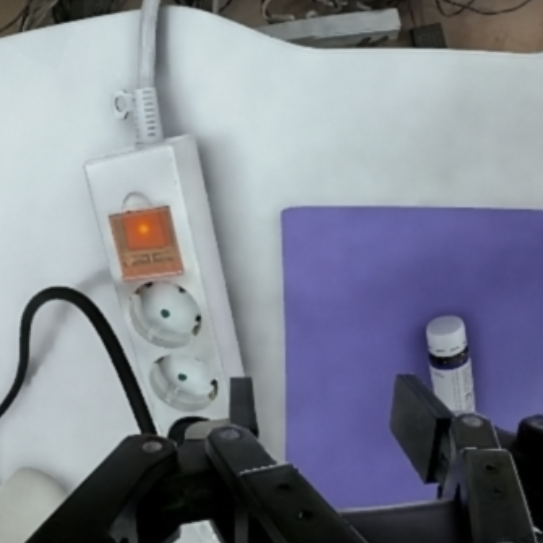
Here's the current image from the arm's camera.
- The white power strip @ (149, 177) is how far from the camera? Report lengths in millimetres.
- Looks like 222 mm.
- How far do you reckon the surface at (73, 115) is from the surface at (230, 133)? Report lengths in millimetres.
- Around 91 mm, point to point.
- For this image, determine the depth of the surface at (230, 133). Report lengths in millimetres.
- 251 mm or so.
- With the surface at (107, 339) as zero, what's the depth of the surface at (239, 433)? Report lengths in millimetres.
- Depth difference is -89 mm.
